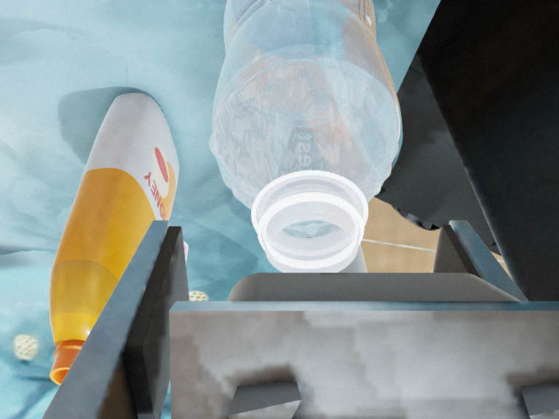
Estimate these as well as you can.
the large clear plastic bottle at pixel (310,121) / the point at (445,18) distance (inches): 15.2
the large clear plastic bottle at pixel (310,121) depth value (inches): 6.8
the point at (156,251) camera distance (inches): 4.4
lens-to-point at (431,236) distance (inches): 45.9
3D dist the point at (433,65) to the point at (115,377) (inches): 18.2
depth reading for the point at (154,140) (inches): 14.8
